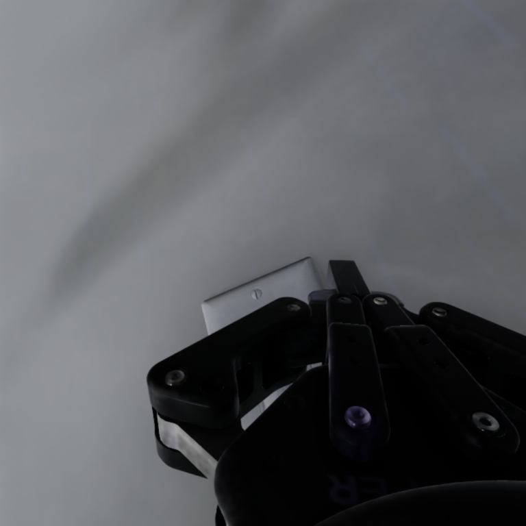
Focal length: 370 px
Input: What would it take, sideways and vertically, for the arm to point at the surface at column 94, row 357?
Options: right by 15.3 cm, down by 8.3 cm | right by 15.3 cm, up by 8.3 cm | left by 15.3 cm, down by 8.3 cm | left by 15.3 cm, up by 8.3 cm
Output: left by 15.3 cm, down by 8.3 cm
Input: How far are the fingers' ends from the surface at column 160, row 302?
Options: 6.1 cm | 13.0 cm
Output: 13.0 cm
Input: Is the surface at column 61, row 242 to the gripper's left or to its right?
Options: left | right
Output: left
Input: How far in front of the end effector tip, along its axis, is the surface at column 61, row 242?
Options: 11.8 cm | 18.6 cm
Output: 11.8 cm
